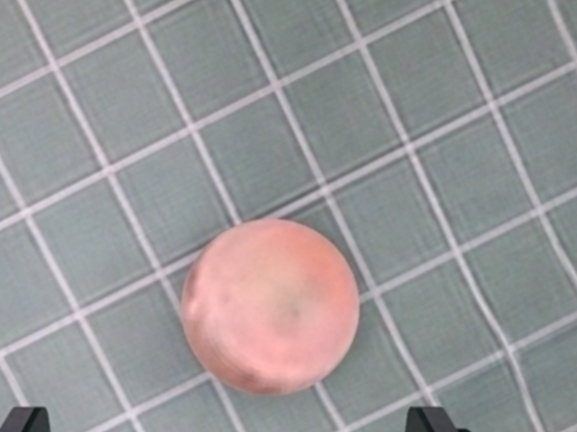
Measure the width of the pale pink ball from the image. About 6.1cm
Distance of the pale pink ball from the lens? About 19.4cm
